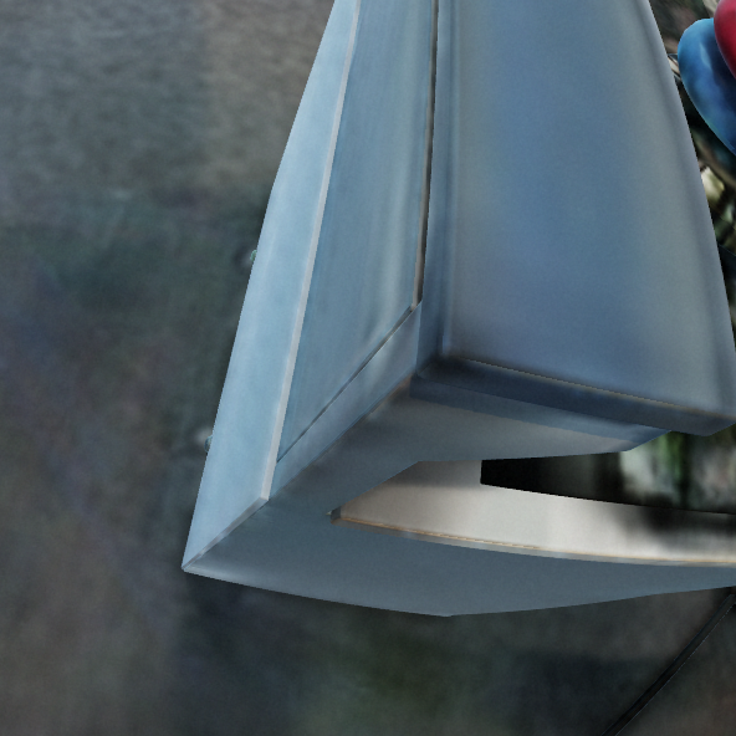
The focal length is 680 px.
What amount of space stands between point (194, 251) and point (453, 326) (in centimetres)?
55.0

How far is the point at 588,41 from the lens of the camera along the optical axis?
11.2 cm

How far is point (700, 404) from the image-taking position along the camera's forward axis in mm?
87

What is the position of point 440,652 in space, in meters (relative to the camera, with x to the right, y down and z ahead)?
(0.064, 0.240, 0.536)

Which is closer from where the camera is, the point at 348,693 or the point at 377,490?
the point at 377,490

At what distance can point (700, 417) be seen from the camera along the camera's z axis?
3.49 inches

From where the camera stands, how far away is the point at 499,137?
0.307ft

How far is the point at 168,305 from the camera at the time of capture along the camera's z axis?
568mm

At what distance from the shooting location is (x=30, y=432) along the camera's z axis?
0.49 m

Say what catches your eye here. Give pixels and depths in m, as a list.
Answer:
- blue-grey box (476,260): 0.084 m

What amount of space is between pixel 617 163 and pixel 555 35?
0.096 ft

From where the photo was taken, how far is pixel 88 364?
52.7 cm

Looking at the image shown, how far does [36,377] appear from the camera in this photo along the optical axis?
1.667ft

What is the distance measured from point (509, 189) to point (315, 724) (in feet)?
1.65

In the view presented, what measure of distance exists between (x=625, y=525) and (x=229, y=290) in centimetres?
45.8

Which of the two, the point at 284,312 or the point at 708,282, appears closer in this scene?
the point at 708,282

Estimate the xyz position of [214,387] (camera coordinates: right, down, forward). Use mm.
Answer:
(-127, 18, 556)

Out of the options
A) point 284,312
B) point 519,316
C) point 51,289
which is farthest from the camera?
point 51,289
